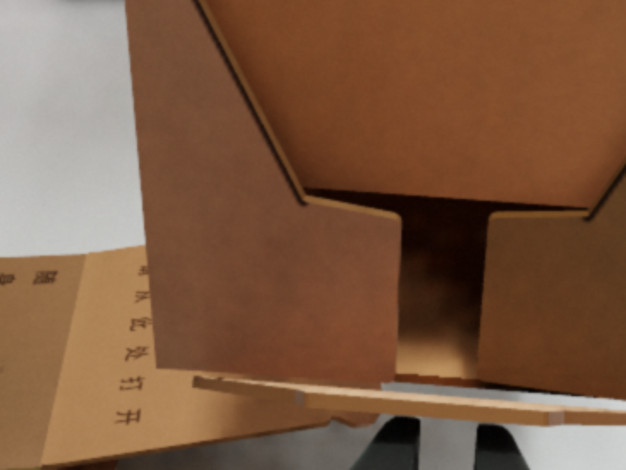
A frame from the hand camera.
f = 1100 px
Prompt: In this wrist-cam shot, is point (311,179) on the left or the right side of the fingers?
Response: Looks like left.

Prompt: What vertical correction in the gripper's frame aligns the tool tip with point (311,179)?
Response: It's 2.4 centimetres up in the gripper's frame.

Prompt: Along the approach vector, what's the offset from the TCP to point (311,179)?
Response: 1.9 centimetres from the fingertips.

